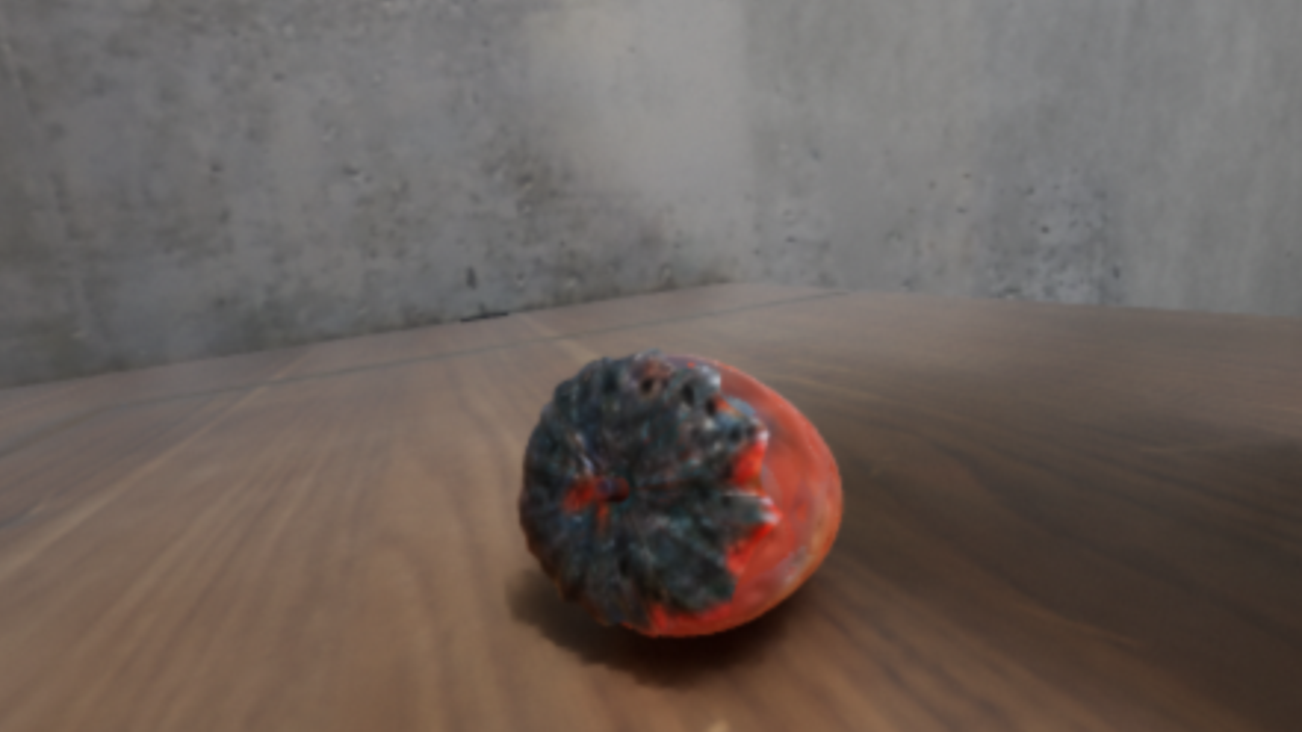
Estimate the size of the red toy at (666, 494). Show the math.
True span ≈ 4.2 cm
Opposite edges: (522, 460), (835, 534)
Span in the image = √((835 − 522)² + (534 − 460)²) = 322 px
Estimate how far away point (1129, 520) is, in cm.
10.9
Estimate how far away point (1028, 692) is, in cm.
7.5
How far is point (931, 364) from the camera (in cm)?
23.0
